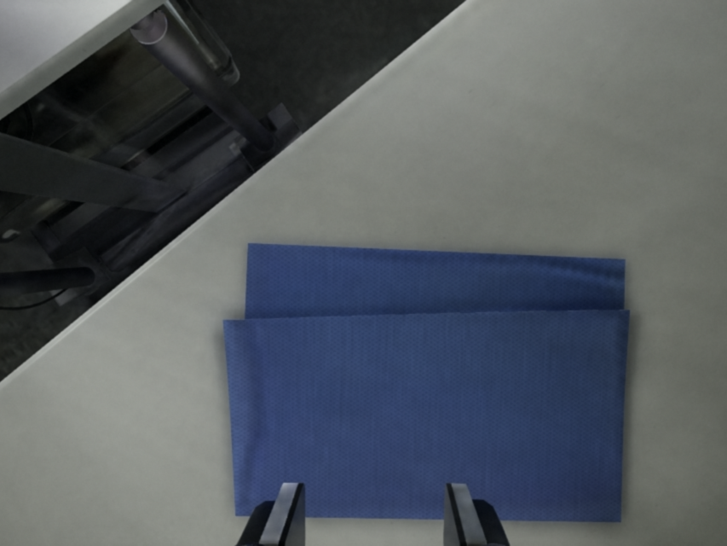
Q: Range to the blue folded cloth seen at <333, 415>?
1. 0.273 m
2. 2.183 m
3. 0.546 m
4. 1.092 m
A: 1
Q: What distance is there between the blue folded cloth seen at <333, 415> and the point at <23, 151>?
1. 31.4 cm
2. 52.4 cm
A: 2
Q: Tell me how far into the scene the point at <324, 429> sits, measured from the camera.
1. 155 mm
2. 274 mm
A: 2
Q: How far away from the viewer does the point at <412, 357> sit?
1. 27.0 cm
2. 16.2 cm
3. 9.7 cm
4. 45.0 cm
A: 1
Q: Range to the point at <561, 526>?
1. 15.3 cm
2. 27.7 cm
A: 2
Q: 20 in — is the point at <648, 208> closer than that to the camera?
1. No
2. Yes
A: 2
